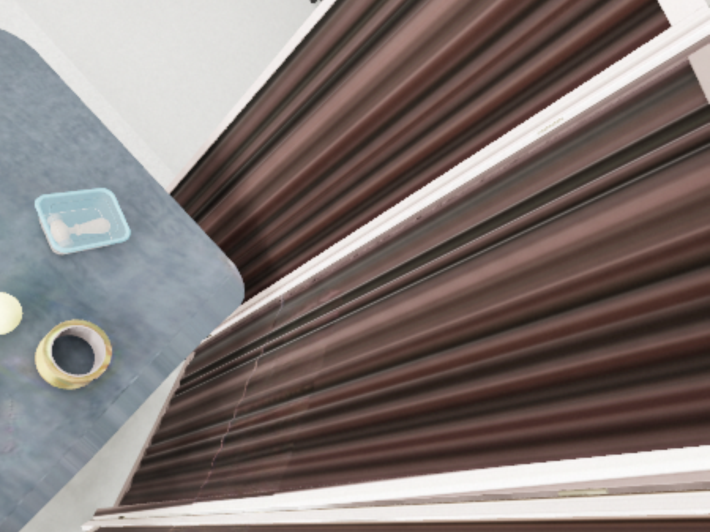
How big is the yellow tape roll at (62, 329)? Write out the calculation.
True size ≈ 12.3 cm
Edge pixels: (74, 320), (74, 388)
Size in pixels = 388 - 320 = 68 px
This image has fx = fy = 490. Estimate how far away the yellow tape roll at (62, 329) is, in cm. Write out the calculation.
Distance = focal length · true size / size in pixels = 490 · 12.3 / 68 = 88.6 cm
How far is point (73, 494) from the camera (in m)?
1.52
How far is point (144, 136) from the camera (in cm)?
218.2
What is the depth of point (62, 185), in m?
1.05
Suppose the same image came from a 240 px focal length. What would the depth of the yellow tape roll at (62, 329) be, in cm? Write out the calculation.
Distance = focal length · true size / size in pixels = 240 · 12.3 / 68 = 43.4 cm
